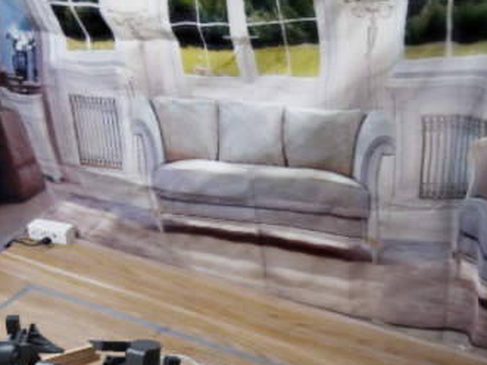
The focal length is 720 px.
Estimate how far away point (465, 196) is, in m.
1.575
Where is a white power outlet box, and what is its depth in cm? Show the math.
Position in the image: (64, 234)
Edge pixels: (29, 232), (74, 232)
Size in pixels = 74 - 29 = 45 px
Physical size: about 14.3 cm
Distance = focal length * physical size / size in pixels = 720 * 14.3 / 45 = 228.8 cm
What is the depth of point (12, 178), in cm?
226.1
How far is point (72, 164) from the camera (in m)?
2.023
